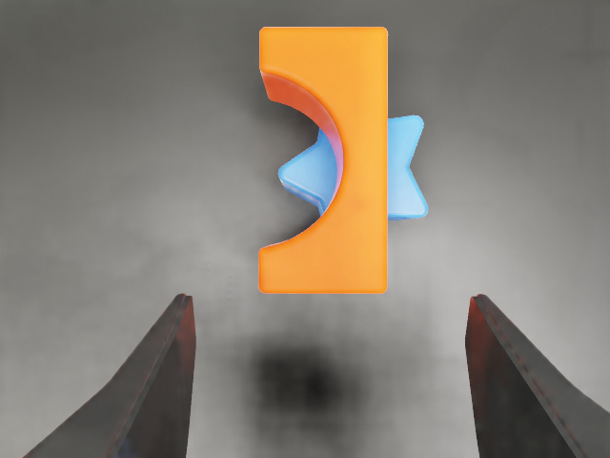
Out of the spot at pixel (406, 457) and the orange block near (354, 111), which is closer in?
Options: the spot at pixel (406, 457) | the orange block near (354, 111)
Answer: the orange block near (354, 111)
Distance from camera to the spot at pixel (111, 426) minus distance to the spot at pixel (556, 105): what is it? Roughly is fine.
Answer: -5 in.
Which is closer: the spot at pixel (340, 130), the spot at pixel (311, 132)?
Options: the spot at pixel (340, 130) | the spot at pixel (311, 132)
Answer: the spot at pixel (340, 130)
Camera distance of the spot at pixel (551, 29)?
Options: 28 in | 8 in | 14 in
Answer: 8 in
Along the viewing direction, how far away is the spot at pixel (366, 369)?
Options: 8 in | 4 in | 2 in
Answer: 8 in
